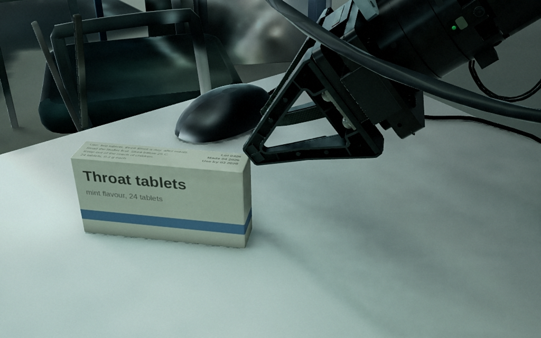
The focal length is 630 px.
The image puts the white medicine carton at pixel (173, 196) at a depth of 0.421 m.
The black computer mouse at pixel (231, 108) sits 0.573 m from the camera.
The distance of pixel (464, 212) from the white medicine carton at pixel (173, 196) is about 0.218 m.
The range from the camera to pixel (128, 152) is 0.426 m.
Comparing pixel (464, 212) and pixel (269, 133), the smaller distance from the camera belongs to pixel (269, 133).
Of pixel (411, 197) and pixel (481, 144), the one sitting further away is pixel (481, 144).
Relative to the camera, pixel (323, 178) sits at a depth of 0.515 m.
